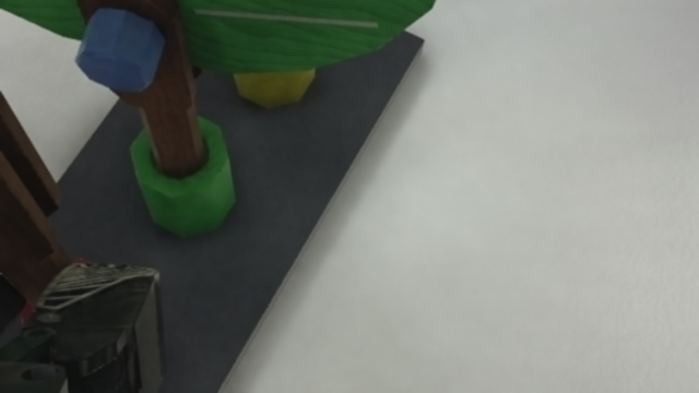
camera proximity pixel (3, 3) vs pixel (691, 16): pixel (3, 3)
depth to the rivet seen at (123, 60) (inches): 8
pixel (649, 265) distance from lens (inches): 14
